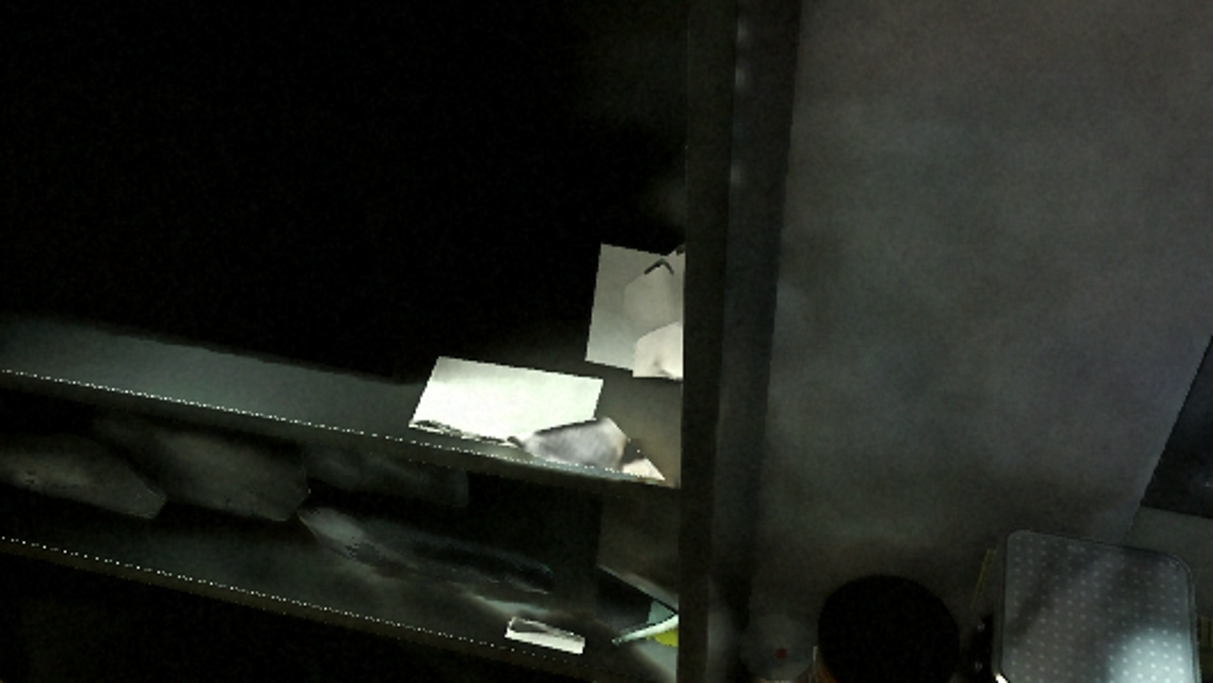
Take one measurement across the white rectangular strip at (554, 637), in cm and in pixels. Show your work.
Physical span ≈ 7.8 cm
Edge pixels: (509, 626), (584, 645)
Span in pixels = √((584 - 509)² + (645 - 626)²) = 77 px
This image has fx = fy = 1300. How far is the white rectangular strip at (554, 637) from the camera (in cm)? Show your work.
Depth = focal length × physical span / span in pixels = 1300 × 7.8 / 77 = 131.7 cm
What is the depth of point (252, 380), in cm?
116.8
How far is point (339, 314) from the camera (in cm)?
111.4
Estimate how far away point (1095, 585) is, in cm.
132.3
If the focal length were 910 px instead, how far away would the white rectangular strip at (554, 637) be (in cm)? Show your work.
Depth = focal length × physical span / span in pixels = 910 × 7.8 / 77 = 92.2 cm
